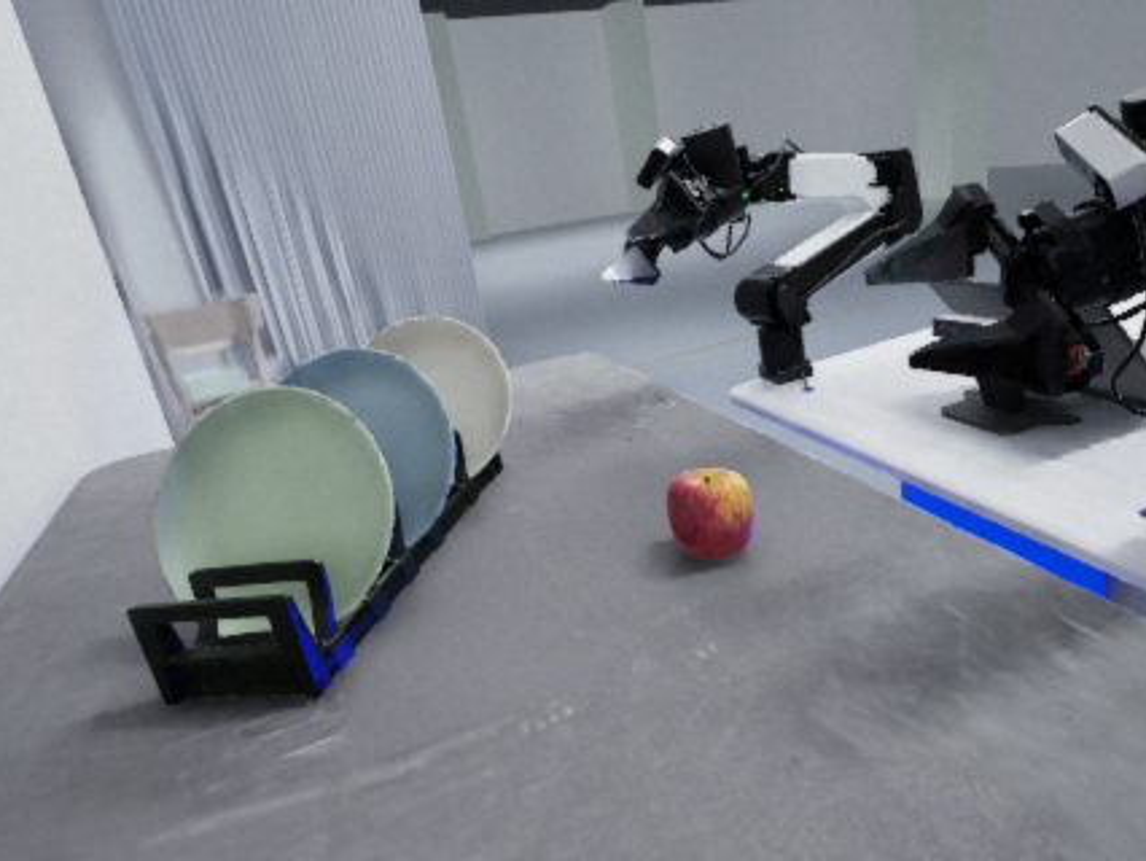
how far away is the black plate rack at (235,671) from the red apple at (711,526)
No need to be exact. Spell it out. Fourteen inches
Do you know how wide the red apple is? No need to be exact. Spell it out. Three inches
